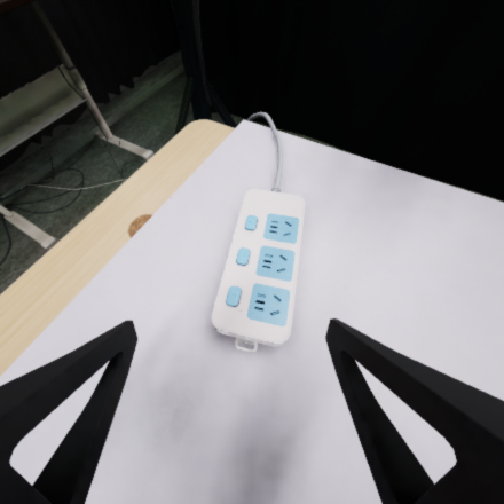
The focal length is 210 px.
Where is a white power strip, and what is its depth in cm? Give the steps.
Pixel: (253, 304)
Edges: (226, 260), (296, 277)
Size in the image = √((296 − 226)² + (277 − 260)²) = 72 px
Actual size ≈ 6.8 cm
Depth = focal length × actual size ÷ size in the image = 210 × 6.8 ÷ 72 = 19.8 cm
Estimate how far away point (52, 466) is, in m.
0.07
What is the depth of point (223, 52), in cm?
114.4
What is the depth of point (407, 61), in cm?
83.1
